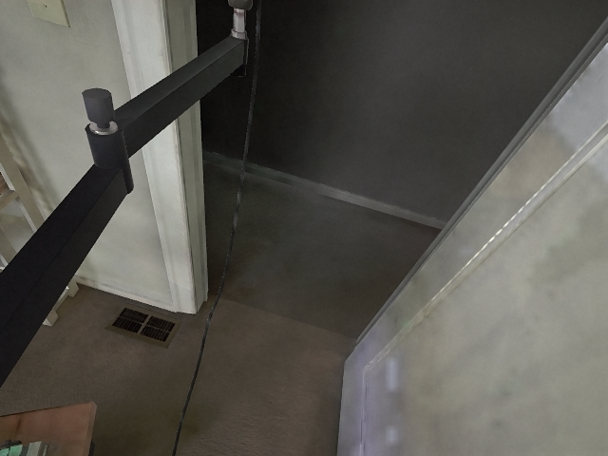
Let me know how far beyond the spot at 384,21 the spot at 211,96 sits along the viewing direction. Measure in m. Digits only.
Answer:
0.45
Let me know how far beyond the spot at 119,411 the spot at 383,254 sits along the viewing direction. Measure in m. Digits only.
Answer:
0.81
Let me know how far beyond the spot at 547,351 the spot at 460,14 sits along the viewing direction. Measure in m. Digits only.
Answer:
0.97
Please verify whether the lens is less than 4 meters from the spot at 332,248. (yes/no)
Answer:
Yes.
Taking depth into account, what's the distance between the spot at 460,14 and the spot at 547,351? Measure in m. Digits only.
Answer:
1.55
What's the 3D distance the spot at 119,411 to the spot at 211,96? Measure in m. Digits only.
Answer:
1.70
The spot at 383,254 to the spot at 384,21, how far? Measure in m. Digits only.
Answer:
1.25
